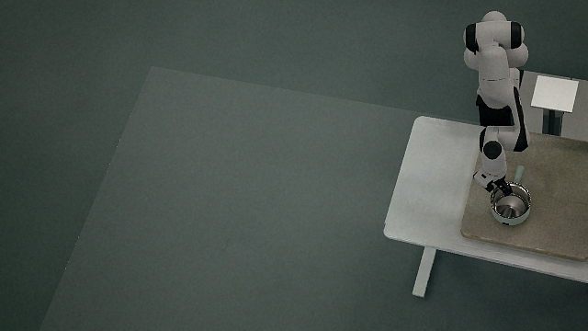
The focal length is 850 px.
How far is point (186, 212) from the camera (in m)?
4.828
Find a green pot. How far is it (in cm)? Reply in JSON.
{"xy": [512, 204], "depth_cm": 352.5}
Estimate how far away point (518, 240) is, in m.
3.464
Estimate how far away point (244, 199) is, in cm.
477.7
